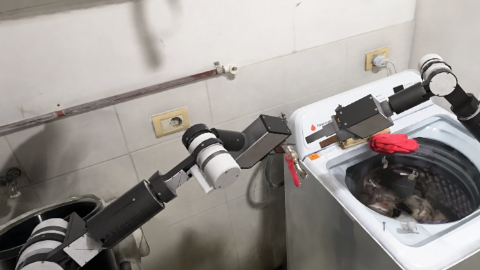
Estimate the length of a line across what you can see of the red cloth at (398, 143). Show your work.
True size ≈ 16.4 cm
Edges: (368, 143), (418, 143)
Size in the image = 418 - 368 = 50 px
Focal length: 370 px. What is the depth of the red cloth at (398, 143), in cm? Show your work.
Distance from the camera = focal length · true size / size in the image = 370 · 16.4 / 50 = 121.4 cm
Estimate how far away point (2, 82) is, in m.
0.996
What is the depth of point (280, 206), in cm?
173.6
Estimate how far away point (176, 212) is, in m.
1.469
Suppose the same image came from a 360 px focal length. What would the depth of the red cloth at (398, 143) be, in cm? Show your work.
Distance from the camera = focal length · true size / size in the image = 360 · 16.4 / 50 = 118.1 cm
